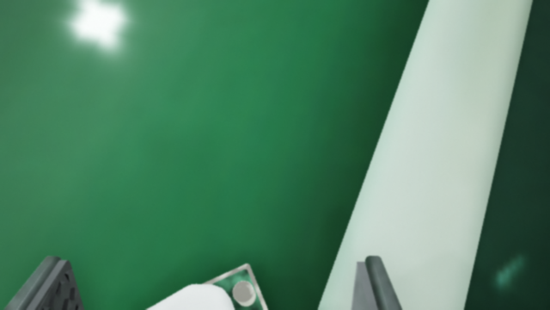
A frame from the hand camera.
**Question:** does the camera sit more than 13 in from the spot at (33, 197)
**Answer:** No.

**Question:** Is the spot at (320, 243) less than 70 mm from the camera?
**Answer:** No.

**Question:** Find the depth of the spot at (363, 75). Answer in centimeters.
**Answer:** 16.2 cm.

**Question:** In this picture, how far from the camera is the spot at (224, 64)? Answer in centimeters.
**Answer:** 16.5 cm.

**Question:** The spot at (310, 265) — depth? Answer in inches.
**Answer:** 5.2 in.

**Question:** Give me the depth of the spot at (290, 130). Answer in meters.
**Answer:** 0.152 m.

